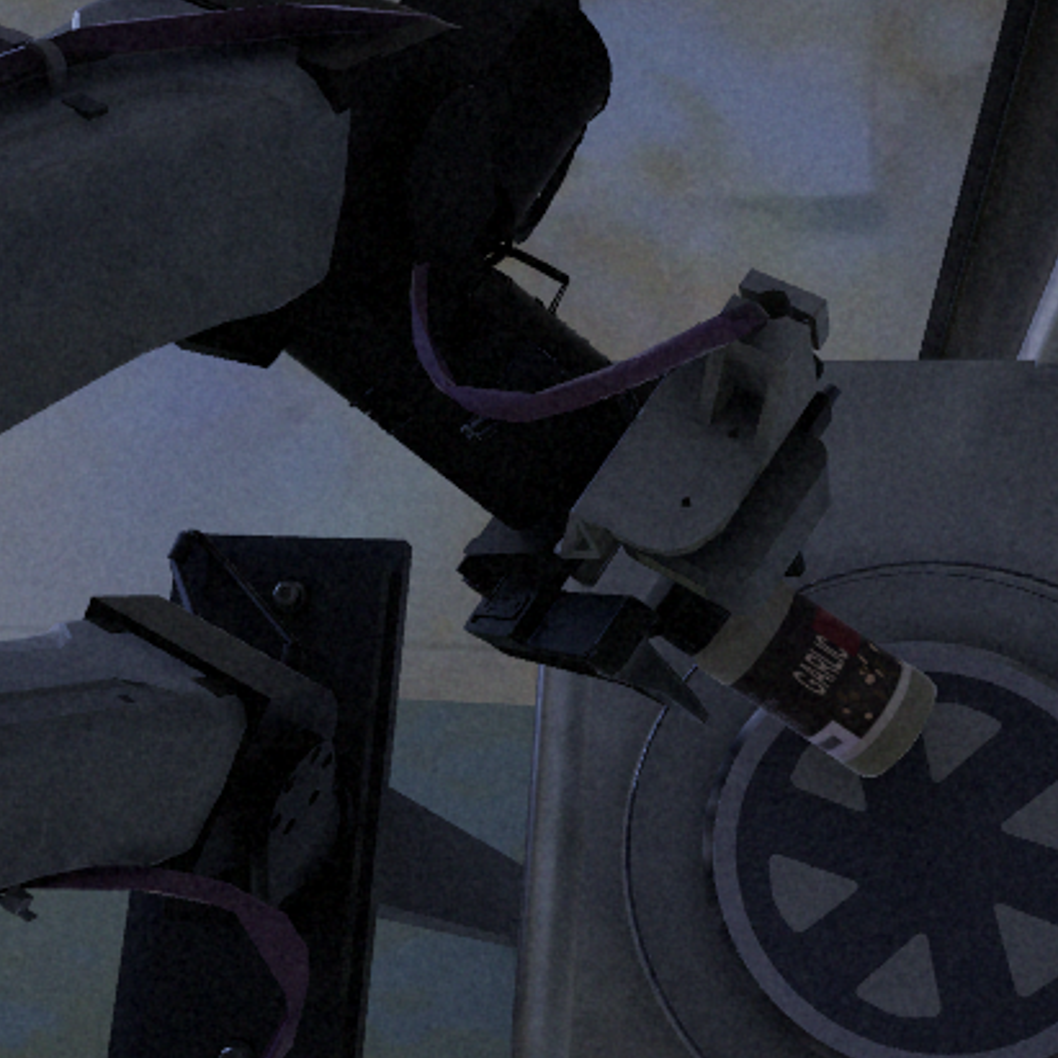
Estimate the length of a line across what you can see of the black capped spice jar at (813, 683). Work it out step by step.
Actual size ≈ 3.9 cm
Opposite edges: (786, 725), (851, 628)
Size in the image = √((851 - 786)² + (725 - 628)²) = 117 px
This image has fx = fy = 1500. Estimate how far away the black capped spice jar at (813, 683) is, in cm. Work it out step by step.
Distance from the camera = focal length × actual size / size in the image = 1500 × 3.9 / 117 = 50.0 cm
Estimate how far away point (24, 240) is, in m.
0.26
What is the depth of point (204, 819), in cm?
43.3
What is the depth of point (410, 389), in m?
0.41
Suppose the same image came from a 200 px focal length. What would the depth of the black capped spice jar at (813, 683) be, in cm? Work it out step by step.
Distance from the camera = focal length × actual size / size in the image = 200 × 3.9 / 117 = 6.7 cm
